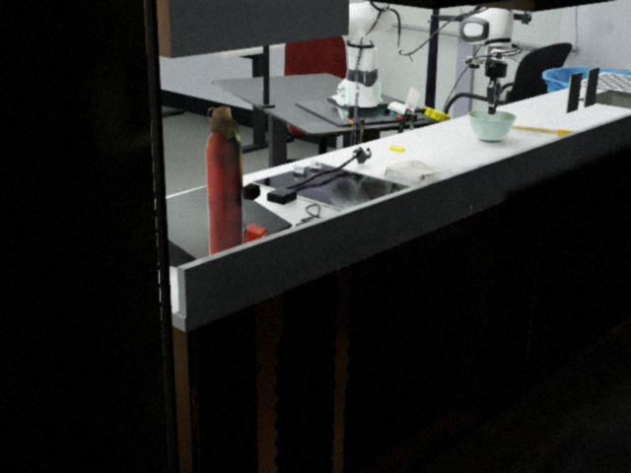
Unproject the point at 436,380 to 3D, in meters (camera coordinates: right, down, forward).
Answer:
(0.366, 0.438, 2.631)

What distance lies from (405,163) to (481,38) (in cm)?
58.4

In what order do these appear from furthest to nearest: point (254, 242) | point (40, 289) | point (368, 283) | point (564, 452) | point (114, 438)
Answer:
point (564, 452), point (368, 283), point (254, 242), point (114, 438), point (40, 289)

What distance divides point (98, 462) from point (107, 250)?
41.2 cm

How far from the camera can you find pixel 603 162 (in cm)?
295.5

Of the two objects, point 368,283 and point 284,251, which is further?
point 368,283

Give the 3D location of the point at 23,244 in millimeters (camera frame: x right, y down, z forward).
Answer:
(-466, 13, 1384)

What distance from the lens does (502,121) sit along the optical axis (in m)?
2.927

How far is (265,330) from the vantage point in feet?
6.158

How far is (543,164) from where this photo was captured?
8.524ft

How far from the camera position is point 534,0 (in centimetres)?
233.5

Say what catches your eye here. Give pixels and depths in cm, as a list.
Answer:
- pale green bowl (494,123): 292.8 cm
- extinguisher (228,223): 179.0 cm
- beige folded cloth (401,171): 256.1 cm

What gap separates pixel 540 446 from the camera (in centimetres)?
282.4

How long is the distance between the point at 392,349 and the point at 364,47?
1371 mm

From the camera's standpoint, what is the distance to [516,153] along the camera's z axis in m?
2.477

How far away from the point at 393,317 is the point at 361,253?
38.8 cm

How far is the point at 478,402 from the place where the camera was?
2.703m

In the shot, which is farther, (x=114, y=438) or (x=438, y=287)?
(x=438, y=287)
